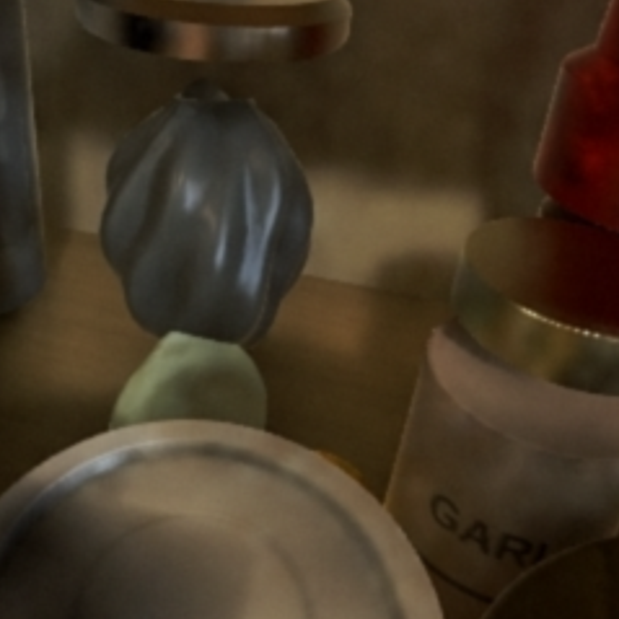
The vector from the canister lid near (123,6) to the surface at (405,335) has a length of 0.18 m.
The vector from the surface at (511,602) to the surface at (53,319) has a length of 0.20 m.
The vector from the surface at (304,464) to the surface at (343,14) has a length of 0.14 m.
